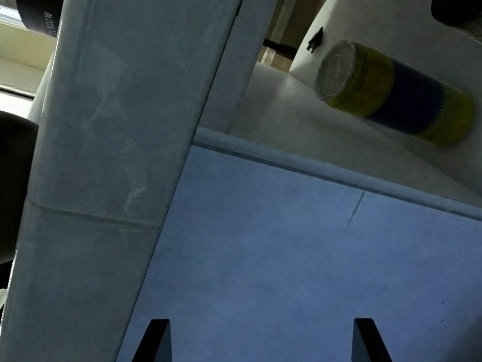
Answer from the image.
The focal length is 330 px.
1. am I lined up on the spot at x=148, y=268 to within 28 millimetres
no
2. remaining gripper advance to the spot at x=240, y=250 in millimetres? Spell it out.
sixty-four millimetres
3. Checking alignment with the spot at x=69, y=292: does the arm go left or right?
left
4. do i go right to grab the spot at x=240, y=250?
no
5. How far does the TCP still need to travel forward to reach the level of the spot at x=69, y=292 in millimetres? Spell it out.
thirty-two millimetres
6. Along the gripper's pointing direction, how far is the fingertip plane from the spot at x=148, y=268 in millimetres? Spell it out.
fifty-one millimetres
